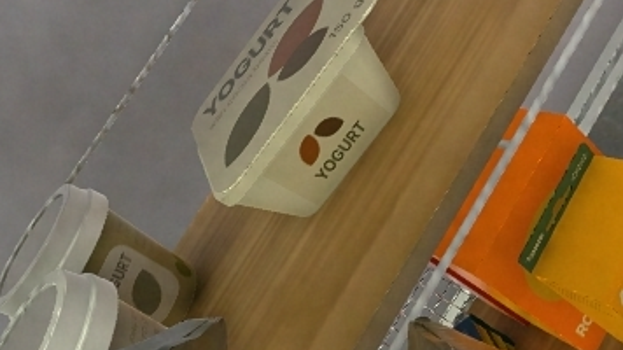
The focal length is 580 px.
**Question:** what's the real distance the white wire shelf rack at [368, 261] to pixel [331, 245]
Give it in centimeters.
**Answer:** 2.6

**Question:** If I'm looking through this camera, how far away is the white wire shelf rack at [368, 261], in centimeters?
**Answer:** 20.9

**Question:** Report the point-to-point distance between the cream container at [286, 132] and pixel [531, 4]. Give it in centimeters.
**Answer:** 10.2

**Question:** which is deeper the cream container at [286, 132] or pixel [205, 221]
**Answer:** pixel [205, 221]

